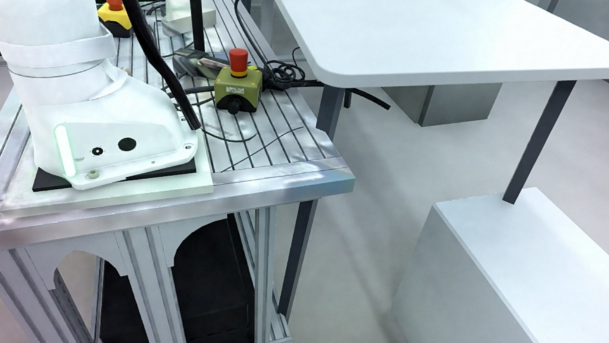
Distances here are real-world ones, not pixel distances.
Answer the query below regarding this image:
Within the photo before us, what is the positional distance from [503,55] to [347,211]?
0.98 meters

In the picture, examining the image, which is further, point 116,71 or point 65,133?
point 116,71

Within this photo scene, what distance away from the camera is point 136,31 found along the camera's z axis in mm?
468

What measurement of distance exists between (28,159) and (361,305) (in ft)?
3.25

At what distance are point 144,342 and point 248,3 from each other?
1412mm

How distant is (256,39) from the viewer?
103.7 cm

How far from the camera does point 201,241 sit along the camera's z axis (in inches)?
39.67

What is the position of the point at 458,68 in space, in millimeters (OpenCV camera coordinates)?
(233, -156, 596)

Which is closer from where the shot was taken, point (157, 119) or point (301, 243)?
point (157, 119)

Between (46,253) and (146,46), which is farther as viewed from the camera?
(46,253)

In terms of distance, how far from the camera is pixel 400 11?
0.79 metres

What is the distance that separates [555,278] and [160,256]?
2.540 feet

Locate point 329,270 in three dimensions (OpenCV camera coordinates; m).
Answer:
(0.085, 0.335, 1.331)

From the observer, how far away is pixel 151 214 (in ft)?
1.75

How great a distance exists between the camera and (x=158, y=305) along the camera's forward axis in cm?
69.3

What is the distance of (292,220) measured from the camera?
1.50 metres

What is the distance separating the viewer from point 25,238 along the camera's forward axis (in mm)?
495
